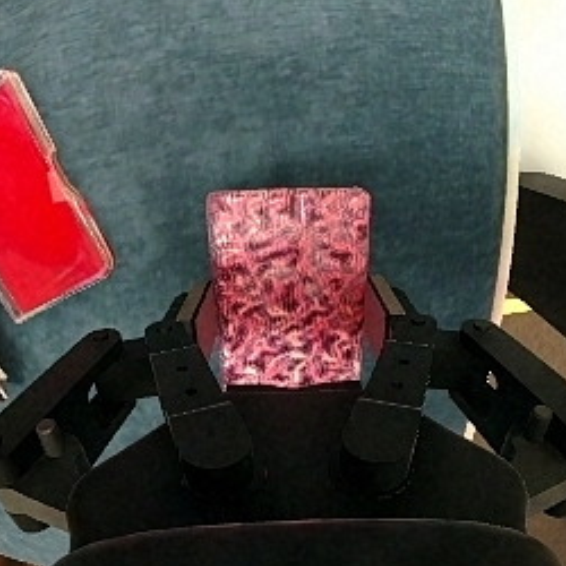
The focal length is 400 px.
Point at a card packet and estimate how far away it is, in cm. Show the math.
Location: (293, 306)
Edge pixels: (213, 291), (364, 285)
Size in the image = sqrt((364 - 213)**2 + (291 - 285)**2) = 151 px
Real size ~ 5.7 cm
Depth = focal length * real size / size in the image = 400 * 5.7 / 151 = 15.1 cm
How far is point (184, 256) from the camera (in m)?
0.205
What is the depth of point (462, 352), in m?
0.103
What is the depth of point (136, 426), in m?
0.242
